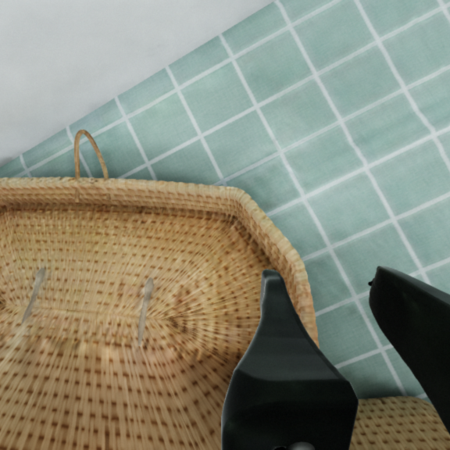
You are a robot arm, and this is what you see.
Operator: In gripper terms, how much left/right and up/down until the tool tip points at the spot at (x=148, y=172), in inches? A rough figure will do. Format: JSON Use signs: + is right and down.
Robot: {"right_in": -4, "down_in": -1}
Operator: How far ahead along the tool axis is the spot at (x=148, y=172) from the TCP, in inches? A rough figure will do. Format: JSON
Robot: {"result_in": 4}
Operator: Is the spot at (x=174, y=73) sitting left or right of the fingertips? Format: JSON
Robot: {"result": "left"}
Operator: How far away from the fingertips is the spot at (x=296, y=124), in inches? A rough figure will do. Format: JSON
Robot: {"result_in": 5}
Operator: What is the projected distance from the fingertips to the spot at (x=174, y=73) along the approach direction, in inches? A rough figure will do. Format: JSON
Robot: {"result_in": 5}
